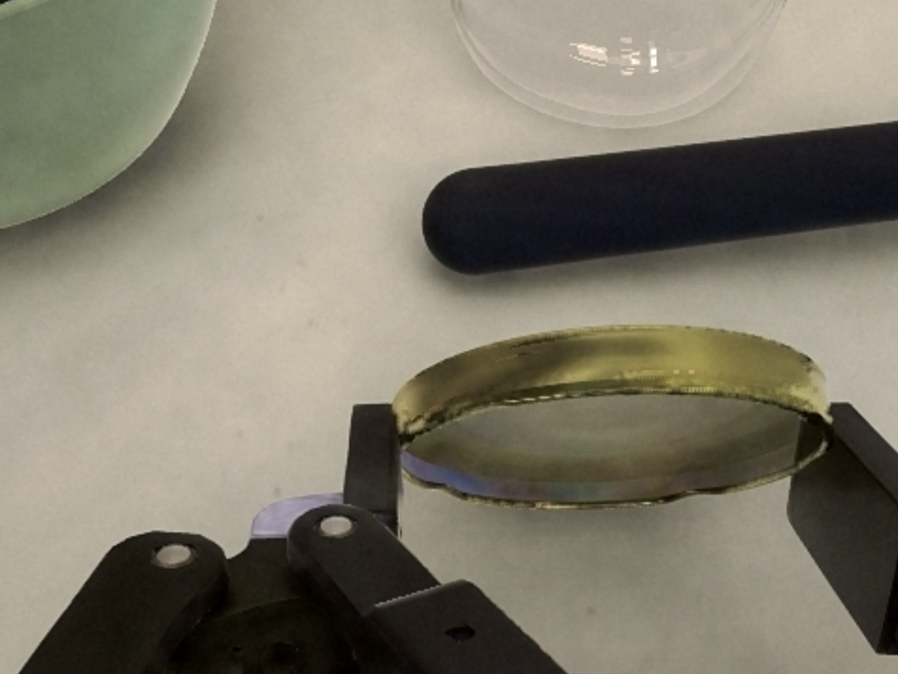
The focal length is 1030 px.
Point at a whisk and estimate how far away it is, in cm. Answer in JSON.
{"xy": [774, 167], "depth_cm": 22.1}
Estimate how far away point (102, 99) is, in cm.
21.4
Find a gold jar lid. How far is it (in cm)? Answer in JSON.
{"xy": [672, 410], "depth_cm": 16.5}
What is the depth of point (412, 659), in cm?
9.3
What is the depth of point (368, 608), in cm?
10.6
